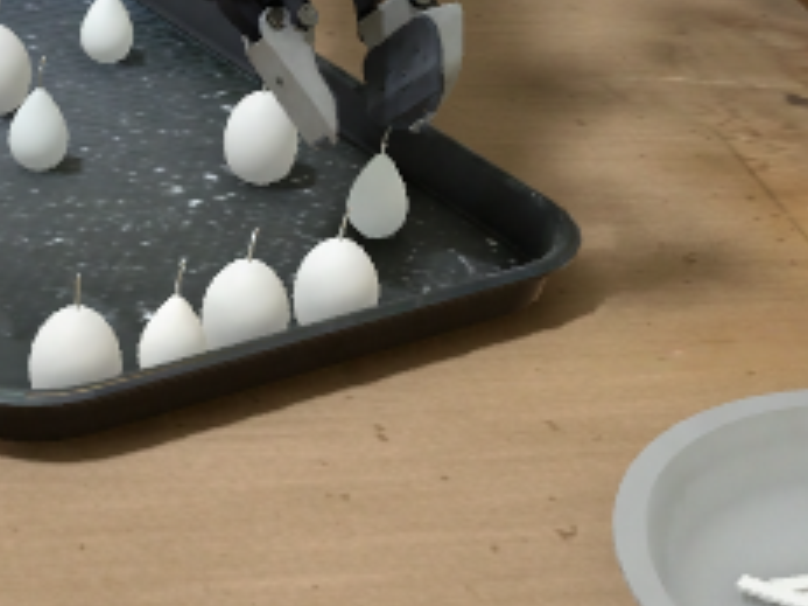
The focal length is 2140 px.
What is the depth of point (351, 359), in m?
0.799
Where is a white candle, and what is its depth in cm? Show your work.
Pixel: (351, 285)
Endpoints: (297, 278), (366, 255)
Size in the image = sqrt((366 - 297)**2 + (278 - 255)**2) = 73 px
Physical size ~ 2.7 cm
Distance = focal length * physical size / size in the image = 2140 * 2.7 / 73 = 79.2 cm
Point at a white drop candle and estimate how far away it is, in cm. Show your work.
Pixel: (383, 187)
Endpoints: (361, 171), (391, 232)
Size in the image = sqrt((391 - 361)**2 + (232 - 171)**2) = 68 px
Physical size ~ 2.8 cm
Distance = focal length * physical size / size in the image = 2140 * 2.8 / 68 = 88.1 cm
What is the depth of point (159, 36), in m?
1.056
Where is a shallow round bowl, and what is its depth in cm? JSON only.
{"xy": [795, 499], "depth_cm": 73.1}
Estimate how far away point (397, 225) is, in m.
0.880
